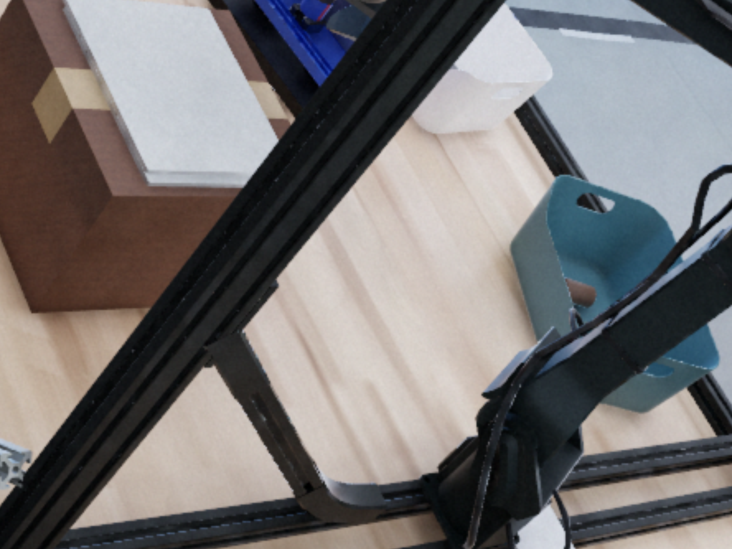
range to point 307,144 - 0.70m
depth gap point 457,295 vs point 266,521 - 0.31m
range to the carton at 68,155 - 1.05m
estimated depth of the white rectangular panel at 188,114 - 1.10m
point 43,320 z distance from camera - 1.09m
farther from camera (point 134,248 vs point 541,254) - point 541,254
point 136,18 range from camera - 1.13m
